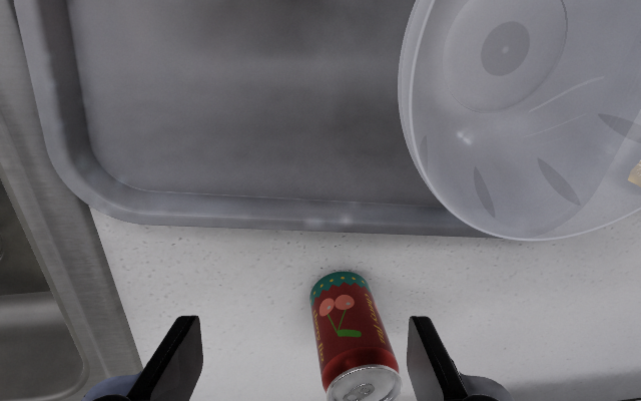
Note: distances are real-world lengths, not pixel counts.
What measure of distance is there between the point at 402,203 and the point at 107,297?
26.0cm

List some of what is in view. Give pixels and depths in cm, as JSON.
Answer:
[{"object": "red soda can", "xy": [345, 347], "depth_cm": 26.0}]

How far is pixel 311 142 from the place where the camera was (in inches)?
10.67

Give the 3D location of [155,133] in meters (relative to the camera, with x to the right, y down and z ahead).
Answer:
(-0.113, -0.046, 0.253)

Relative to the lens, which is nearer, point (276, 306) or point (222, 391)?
point (276, 306)

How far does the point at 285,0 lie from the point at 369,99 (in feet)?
0.273

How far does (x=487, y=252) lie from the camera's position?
0.351 metres

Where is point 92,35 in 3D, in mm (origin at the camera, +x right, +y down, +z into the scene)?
(-136, -98, 220)

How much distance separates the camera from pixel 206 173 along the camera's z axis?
0.272 meters

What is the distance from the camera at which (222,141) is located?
26.2 centimetres

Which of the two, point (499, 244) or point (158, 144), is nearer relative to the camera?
point (158, 144)

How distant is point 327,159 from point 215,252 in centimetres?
12.2

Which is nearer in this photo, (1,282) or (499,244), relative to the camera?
(499,244)

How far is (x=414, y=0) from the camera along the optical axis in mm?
234

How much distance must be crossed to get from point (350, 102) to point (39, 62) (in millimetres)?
187

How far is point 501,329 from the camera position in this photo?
41.1 cm

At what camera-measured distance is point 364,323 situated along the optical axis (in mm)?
277

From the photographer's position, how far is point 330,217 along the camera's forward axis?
289 mm
